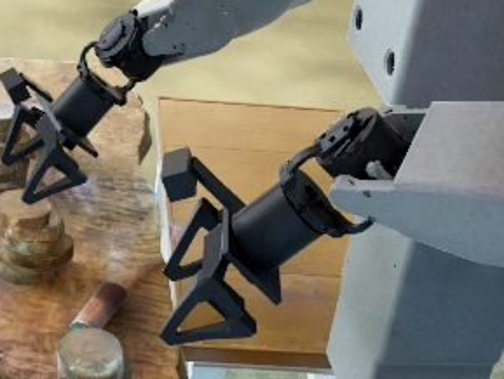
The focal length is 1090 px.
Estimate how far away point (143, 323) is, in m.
1.362
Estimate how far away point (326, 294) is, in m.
2.010
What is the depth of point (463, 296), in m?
1.269
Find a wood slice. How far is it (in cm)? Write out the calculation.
Position in the image: (98, 360)
Edges: (57, 358), (122, 358)
Span in the image = 122 - 57 = 65 px
True span: about 6.9 cm
Depth = focal length * true span / span in the image = 1090 * 6.9 / 65 = 115.7 cm
